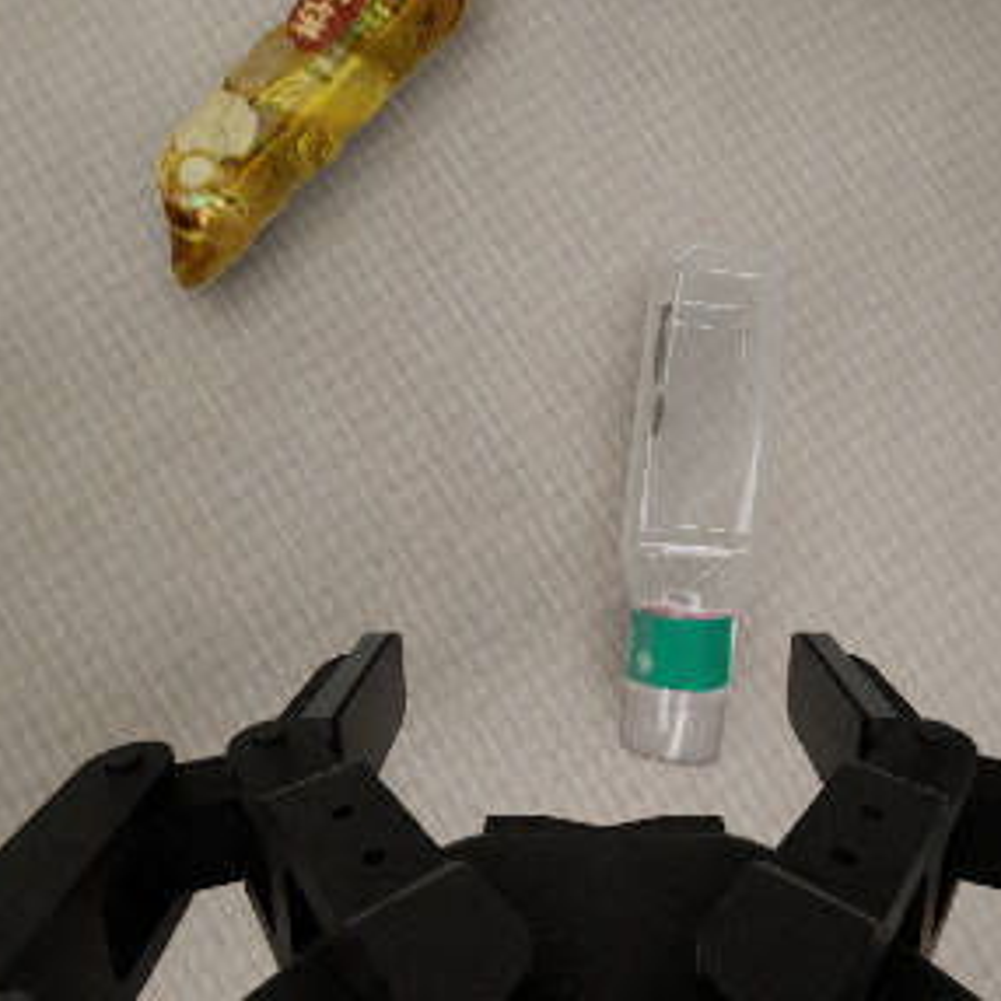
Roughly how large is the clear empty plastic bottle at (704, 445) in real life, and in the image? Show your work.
True span ≈ 18.0 cm
Endpoints: (676, 695), (728, 241)
Span in pixels = √((728 − 676)² + (695 − 241)²) = 457 px
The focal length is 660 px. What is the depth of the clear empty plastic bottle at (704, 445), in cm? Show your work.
Distance from the camera = focal length × true span / span in pixels = 660 × 18.0 / 457 = 26.0 cm
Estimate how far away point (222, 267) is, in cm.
30.9
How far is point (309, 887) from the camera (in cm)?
7.0
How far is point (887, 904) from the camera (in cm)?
6.5
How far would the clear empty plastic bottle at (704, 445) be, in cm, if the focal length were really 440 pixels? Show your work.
Distance from the camera = focal length × true span / span in pixels = 440 × 18.0 / 457 = 17.3 cm
